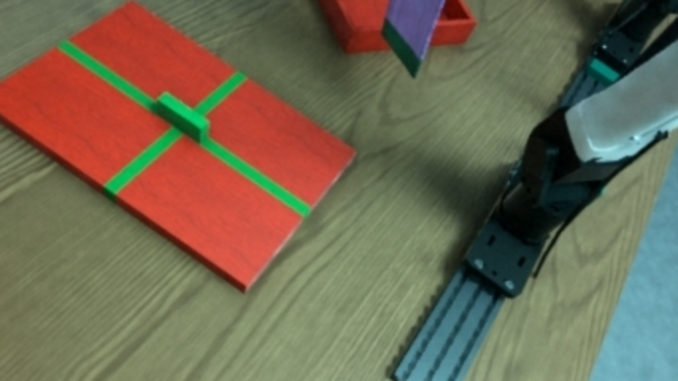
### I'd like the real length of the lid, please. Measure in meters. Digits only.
0.33

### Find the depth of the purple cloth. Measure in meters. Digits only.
0.61

